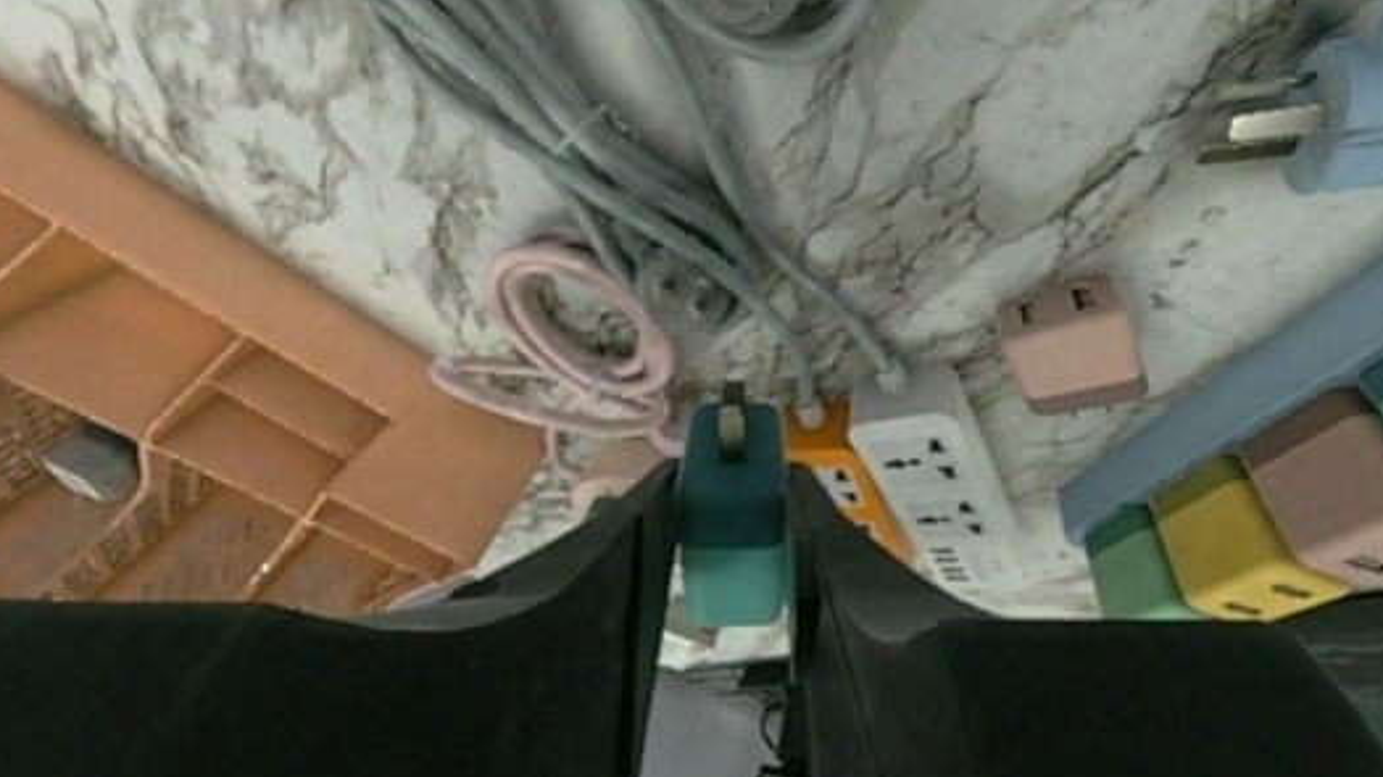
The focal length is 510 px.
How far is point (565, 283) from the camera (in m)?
0.250
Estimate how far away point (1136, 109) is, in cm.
15.2
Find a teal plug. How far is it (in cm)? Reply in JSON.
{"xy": [731, 564], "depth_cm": 12.3}
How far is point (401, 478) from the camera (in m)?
0.277
